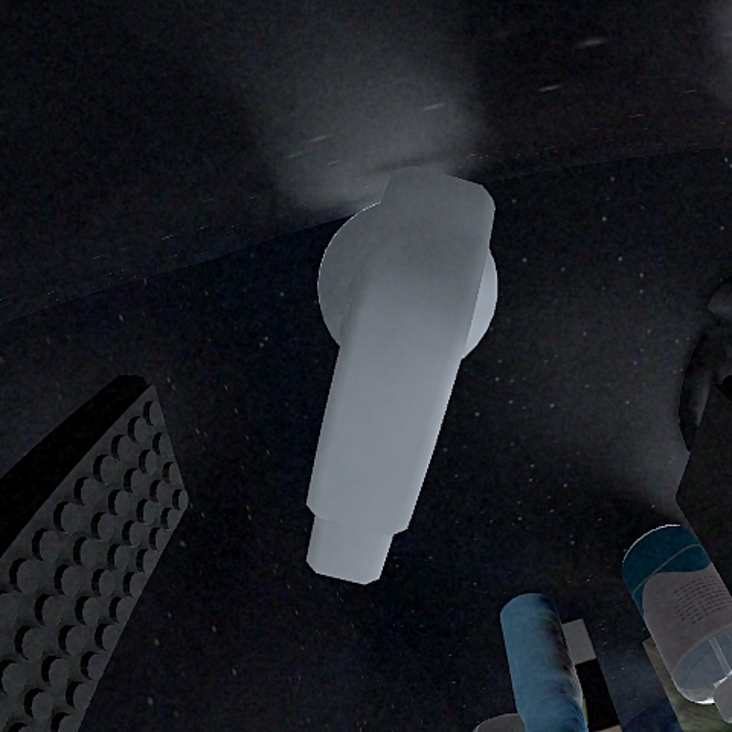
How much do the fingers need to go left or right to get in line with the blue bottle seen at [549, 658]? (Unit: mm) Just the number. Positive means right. 83
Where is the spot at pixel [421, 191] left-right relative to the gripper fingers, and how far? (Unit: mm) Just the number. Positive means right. -2
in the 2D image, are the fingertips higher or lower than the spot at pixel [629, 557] higher
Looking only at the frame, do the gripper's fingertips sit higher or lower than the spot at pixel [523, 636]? higher
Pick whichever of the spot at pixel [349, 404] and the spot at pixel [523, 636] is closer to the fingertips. spot at pixel [349, 404]
